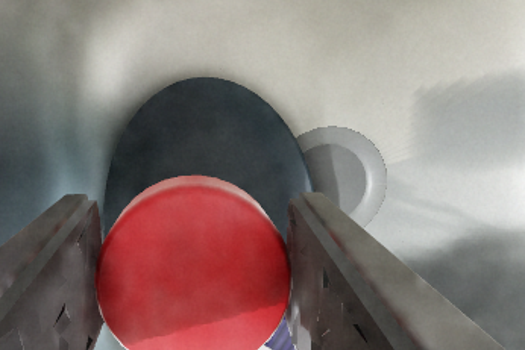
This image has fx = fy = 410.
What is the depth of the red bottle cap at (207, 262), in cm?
6.9
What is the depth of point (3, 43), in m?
0.19
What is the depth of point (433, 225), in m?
0.31
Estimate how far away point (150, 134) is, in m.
0.28
